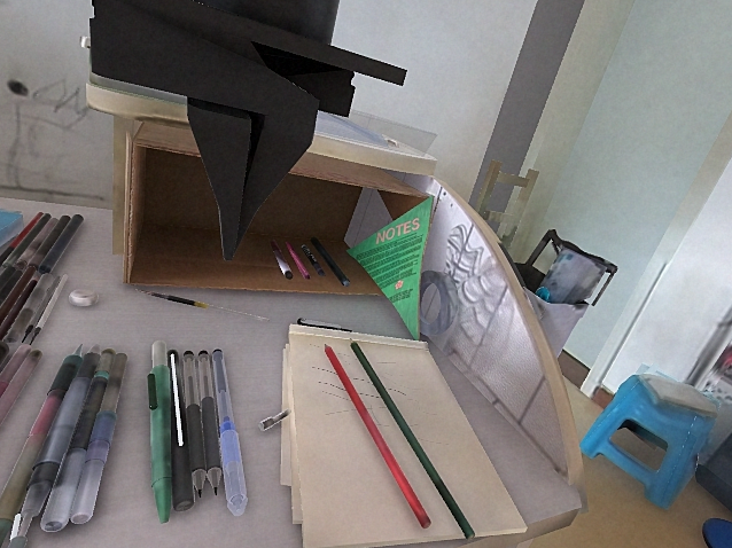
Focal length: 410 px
### How far apart are the point at (345, 484) and the green printed card at pixel (398, 258) in real space, point to point?
A. 28 cm
B. 16 cm
C. 48 cm
A

### How far does the green printed card at pixel (398, 258) lie from the point of view of this shot?
A. 74 cm
B. 46 cm
B

### distance from camera to the blue stool at pixel (668, 423)?
A. 321 cm
B. 203 cm
C. 129 cm
D. 82 cm
C

